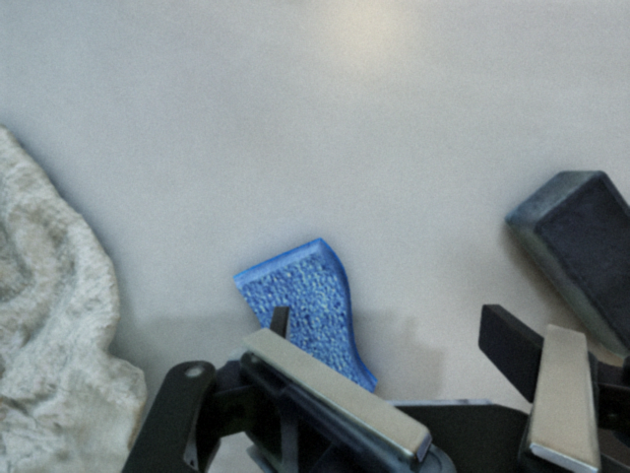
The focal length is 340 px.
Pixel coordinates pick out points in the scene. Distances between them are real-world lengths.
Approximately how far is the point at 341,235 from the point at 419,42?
127 millimetres

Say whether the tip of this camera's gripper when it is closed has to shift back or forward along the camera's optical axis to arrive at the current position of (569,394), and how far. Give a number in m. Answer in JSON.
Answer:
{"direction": "back", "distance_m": 0.088}

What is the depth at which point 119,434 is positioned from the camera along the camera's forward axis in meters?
0.21

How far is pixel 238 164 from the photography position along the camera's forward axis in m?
0.22

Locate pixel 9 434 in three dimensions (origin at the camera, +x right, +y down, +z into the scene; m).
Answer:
(-0.197, 0.127, 0.219)

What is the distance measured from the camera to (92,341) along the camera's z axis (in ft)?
0.61

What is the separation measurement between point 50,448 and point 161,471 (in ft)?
0.72

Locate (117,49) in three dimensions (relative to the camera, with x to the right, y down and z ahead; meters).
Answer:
(-0.119, -0.112, 0.205)

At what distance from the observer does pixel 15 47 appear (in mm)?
204

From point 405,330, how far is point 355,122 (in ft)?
0.48

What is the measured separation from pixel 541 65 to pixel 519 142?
0.05m

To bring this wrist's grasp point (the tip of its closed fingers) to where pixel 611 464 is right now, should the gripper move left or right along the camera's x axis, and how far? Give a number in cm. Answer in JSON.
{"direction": "right", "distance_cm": 3.0}

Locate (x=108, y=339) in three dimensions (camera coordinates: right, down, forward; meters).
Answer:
(-0.118, 0.059, 0.195)

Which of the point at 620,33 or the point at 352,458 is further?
the point at 620,33

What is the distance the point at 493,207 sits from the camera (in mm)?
226

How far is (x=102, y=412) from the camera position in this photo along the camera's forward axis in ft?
0.67

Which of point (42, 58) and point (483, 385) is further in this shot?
point (483, 385)

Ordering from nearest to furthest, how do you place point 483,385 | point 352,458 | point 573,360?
point 352,458 → point 573,360 → point 483,385

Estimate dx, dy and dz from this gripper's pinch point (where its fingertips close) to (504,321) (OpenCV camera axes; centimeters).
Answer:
(4.3, -0.4, -3.1)

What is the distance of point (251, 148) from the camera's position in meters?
0.22

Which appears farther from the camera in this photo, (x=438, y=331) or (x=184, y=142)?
(x=438, y=331)

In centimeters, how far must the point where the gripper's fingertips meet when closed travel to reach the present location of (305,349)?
7.9

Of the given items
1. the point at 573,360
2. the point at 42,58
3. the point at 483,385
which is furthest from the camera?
the point at 483,385

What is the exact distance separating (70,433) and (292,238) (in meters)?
0.18

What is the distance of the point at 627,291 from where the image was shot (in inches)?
8.10

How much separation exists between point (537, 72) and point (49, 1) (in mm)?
296

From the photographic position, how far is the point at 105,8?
0.20 metres
